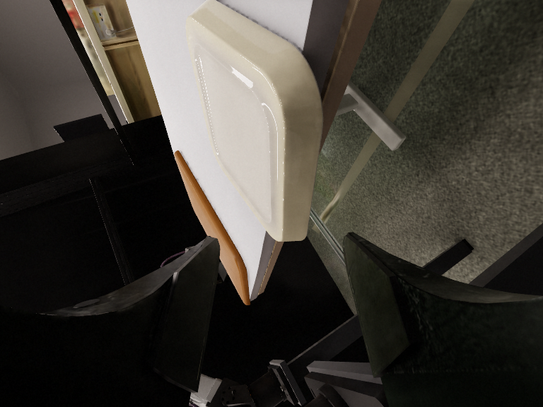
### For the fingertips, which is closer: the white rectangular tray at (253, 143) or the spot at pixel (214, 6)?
white rectangular tray at (253, 143)

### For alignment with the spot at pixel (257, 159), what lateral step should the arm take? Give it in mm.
13 to the left

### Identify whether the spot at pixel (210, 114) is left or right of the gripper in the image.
left

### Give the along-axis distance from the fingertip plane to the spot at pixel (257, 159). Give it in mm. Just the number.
61

